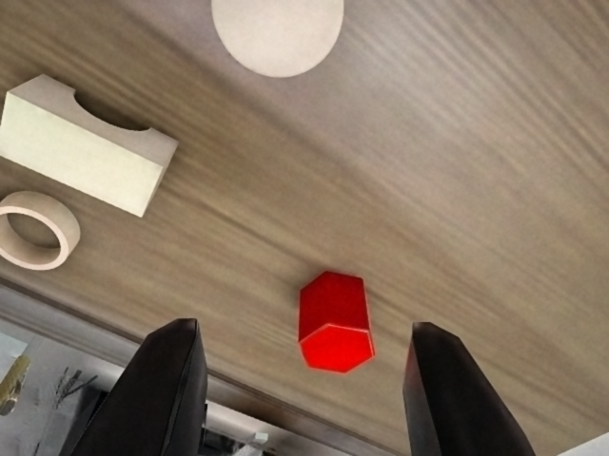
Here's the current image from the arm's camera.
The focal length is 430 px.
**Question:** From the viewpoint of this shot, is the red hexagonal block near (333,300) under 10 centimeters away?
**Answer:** No.

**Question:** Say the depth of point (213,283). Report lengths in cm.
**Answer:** 25.1 centimeters.

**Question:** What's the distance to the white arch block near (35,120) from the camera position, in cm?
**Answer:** 16.6 centimeters.

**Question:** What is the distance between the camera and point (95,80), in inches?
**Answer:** 7.2 inches.

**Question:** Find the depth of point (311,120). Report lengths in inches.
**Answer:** 7.6 inches.

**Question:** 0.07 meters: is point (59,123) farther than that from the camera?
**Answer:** Yes.

